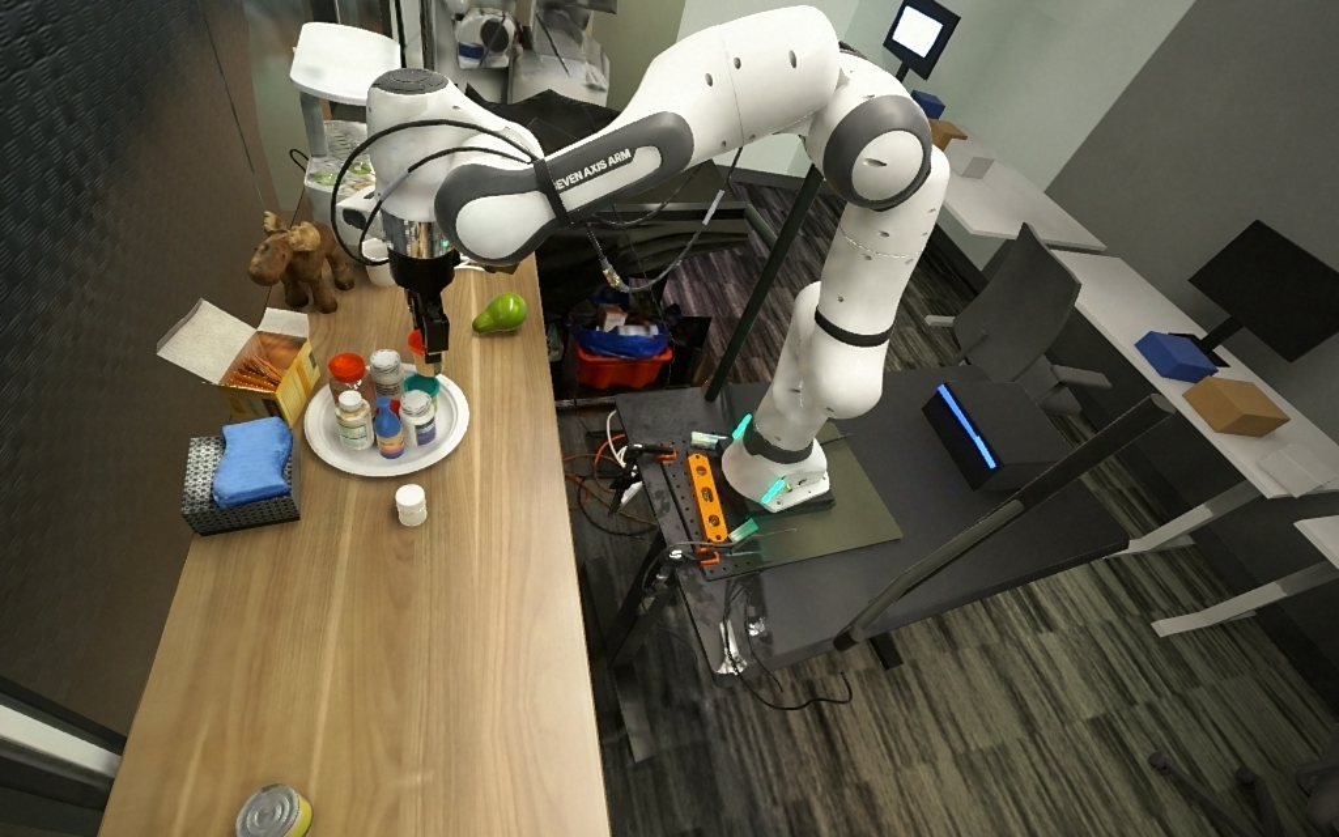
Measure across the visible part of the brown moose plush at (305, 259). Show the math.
Real size ≈ 14.9 cm
Edges: (292, 307), (317, 221)
Size in pixels = √((317 − 292)² + (307 − 221)²) = 90 px
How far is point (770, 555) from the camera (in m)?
1.04
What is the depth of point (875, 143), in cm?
52.7
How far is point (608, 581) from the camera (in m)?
1.85
